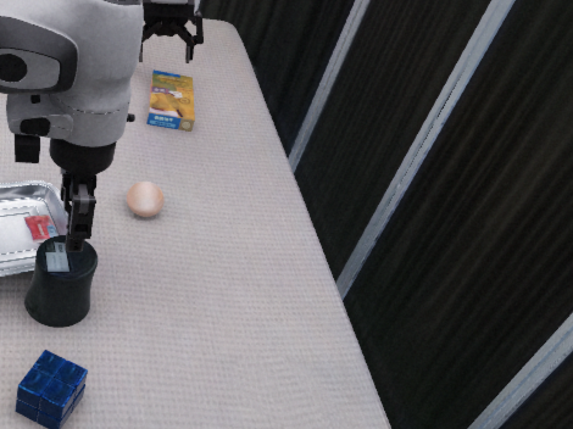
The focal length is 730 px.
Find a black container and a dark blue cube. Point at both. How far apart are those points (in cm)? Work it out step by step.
Black container: at (62, 280), depth: about 93.8 cm
Dark blue cube: at (56, 388), depth: about 86.4 cm
Gap across the image: about 12.0 cm
Depth gap = 93.8 - 86.4 = 7.4 cm
Straight-line distance = sqrt(gap across the image^2 + depth gap^2) = sqrt(12.0^2 + 7.4^2) = 14.1 cm
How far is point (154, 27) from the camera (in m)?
1.361
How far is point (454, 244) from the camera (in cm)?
143.8
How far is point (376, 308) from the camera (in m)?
1.688
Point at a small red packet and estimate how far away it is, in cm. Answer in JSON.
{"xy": [40, 223], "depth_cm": 110.6}
